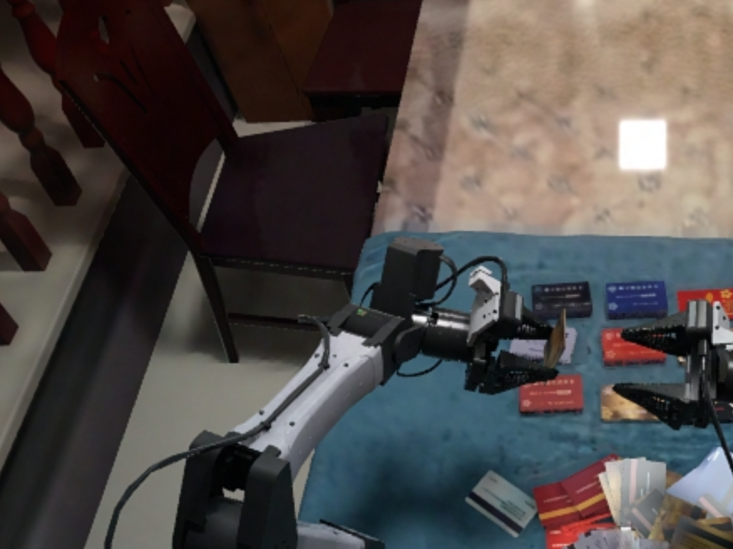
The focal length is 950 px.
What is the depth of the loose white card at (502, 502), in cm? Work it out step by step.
Actual span: about 8.4 cm
Opposite edges: (477, 484), (528, 521)
Span in pixels = sqrt((528 - 477)^2 + (521 - 484)^2) = 63 px
Depth = focal length * actual span / span in pixels = 950 * 8.4 / 63 = 126.7 cm
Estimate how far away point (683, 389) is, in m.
0.97
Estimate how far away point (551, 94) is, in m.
1.77
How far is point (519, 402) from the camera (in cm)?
132.4
